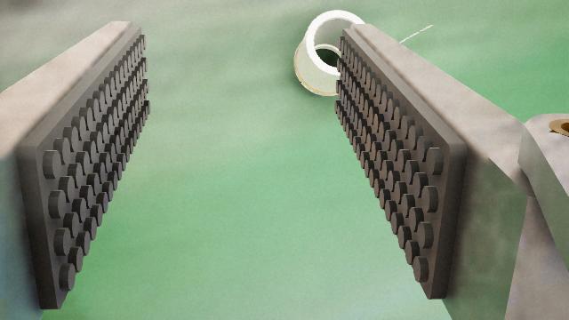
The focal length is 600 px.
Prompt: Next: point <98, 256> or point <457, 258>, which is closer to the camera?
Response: point <457, 258>

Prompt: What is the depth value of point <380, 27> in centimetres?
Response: 25.1

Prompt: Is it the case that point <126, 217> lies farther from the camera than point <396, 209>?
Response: yes

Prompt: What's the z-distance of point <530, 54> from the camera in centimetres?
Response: 25.8

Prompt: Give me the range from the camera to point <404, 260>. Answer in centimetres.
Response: 23.8

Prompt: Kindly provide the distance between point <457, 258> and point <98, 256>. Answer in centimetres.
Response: 18.2

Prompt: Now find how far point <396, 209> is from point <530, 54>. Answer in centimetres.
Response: 20.0

